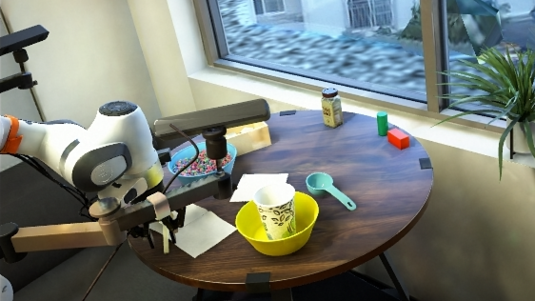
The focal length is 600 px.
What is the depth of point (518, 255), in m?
1.95
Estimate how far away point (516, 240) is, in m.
1.92
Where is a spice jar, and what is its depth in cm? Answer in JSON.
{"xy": [336, 120], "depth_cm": 170.9}
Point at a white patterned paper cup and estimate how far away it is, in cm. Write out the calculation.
Position in the image: (280, 197)
Opposite edges: (260, 217), (294, 204)
Size in the image = sqrt((294 - 260)^2 + (217 - 204)^2) = 36 px
Physical size: about 7.3 cm
Depth = focal length * physical size / size in the image = 600 * 7.3 / 36 = 121.7 cm
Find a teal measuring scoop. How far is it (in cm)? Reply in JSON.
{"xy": [324, 187], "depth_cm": 143.9}
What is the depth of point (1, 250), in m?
0.86
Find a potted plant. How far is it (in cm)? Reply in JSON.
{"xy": [516, 103], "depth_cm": 172.4}
